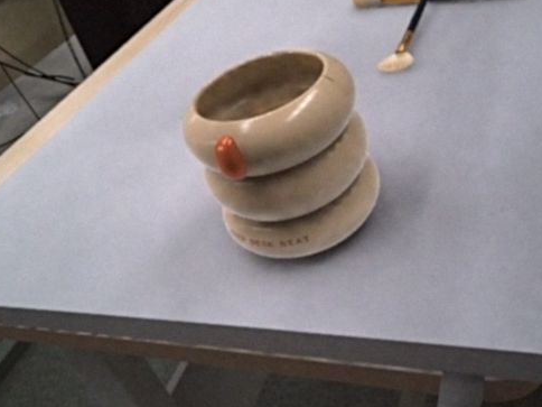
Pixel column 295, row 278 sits 0.369 metres from the camera.
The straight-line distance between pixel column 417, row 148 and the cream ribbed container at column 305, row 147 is 0.136 metres.
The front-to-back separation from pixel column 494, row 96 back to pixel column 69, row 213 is 0.069 metres.
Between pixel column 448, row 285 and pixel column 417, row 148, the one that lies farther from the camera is pixel column 417, row 148.
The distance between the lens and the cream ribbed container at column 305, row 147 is 0.326 metres.
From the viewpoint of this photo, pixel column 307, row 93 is 0.326 metres away.
